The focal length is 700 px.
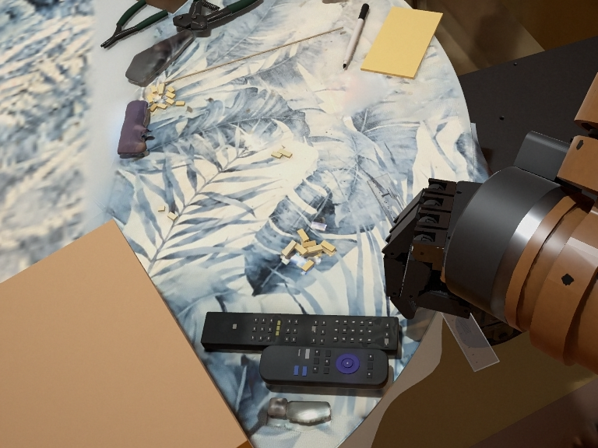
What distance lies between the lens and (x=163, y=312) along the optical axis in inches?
27.39

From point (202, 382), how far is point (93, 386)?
0.107 meters

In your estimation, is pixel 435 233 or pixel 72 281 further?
pixel 72 281

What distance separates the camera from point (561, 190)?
0.438 metres

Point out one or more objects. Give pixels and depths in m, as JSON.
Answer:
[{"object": "short black remote control", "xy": [279, 363], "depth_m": 0.756}, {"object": "yellow board", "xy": [393, 49], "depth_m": 1.043}, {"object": "long black remote control", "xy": [378, 330], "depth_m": 0.767}, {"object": "dark grey elongated slab", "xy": [142, 69], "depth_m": 1.089}, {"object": "grey gadget", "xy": [292, 411], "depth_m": 0.735}, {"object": "green pliers", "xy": [195, 19], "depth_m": 1.132}]

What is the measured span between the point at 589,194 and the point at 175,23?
2.643 feet

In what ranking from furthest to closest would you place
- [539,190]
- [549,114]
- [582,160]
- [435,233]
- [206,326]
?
[549,114], [206,326], [435,233], [539,190], [582,160]

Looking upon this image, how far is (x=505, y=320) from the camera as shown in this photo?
0.450m

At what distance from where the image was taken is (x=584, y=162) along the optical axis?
40.9cm

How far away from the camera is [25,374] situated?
2.227ft

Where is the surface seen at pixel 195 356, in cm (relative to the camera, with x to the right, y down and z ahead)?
(-9.9, 12.6, 66.2)

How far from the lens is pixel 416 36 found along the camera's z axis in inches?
41.40

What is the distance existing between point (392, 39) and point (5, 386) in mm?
721

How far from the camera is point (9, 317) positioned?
721 mm

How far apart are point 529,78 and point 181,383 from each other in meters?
1.129

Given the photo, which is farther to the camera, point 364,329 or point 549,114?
point 549,114

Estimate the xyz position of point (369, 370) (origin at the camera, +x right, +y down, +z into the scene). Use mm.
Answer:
(74, 155, 735)

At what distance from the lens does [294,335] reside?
2.556 feet
